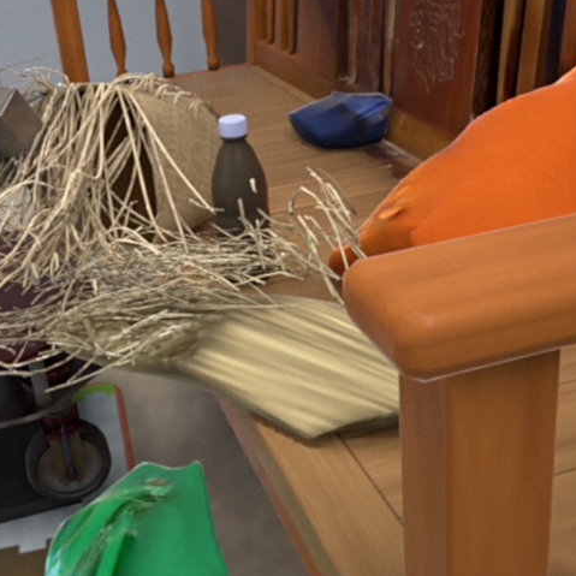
Tell me the distance from the viewpoint to the surface at (x=361, y=415). Answer in centimeters. Tell me briefly.
Estimated at 80.3cm.

Is the gap between the camera and the green bag at (x=162, y=556) smaller than 100cm? Write 1 for yes and 0 for no.
1

Report the point-to-point distance between the surface at (x=368, y=431) and the blue cloth bag at (x=337, y=126). Answer in centimeters. Tell me briefly.
It comes to 84.8cm.

